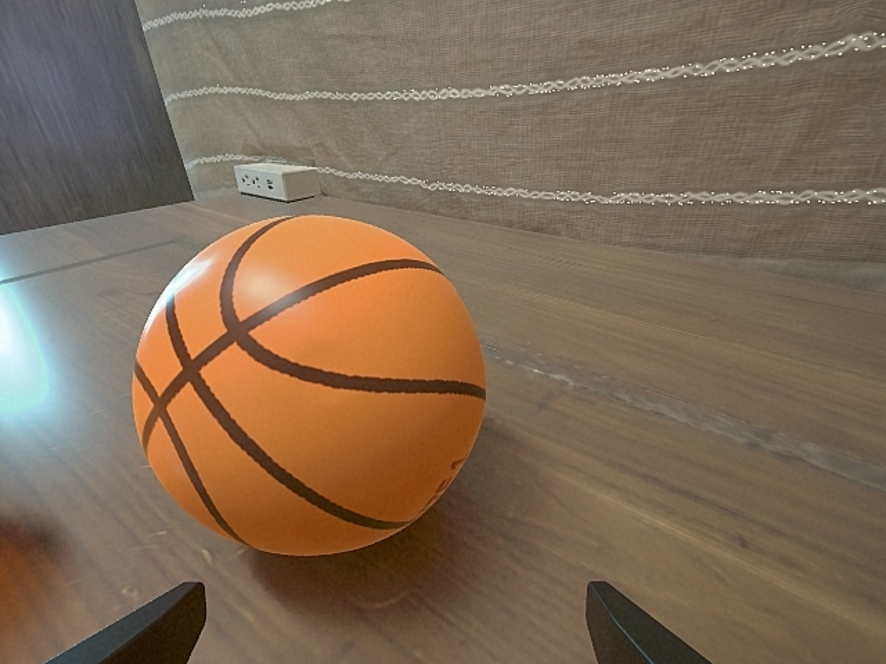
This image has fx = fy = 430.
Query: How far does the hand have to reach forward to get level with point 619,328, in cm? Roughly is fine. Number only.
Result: 22
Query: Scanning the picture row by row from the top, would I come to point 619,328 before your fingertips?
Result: Yes
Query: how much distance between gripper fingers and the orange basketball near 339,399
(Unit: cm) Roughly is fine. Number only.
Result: 5
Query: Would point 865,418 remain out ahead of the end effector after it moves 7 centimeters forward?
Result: Yes
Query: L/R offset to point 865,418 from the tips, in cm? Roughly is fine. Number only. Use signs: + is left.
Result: -23
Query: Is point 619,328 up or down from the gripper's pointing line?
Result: up
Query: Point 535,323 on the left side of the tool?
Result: No
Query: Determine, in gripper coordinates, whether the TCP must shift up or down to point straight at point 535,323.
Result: up
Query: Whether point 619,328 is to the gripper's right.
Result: Yes
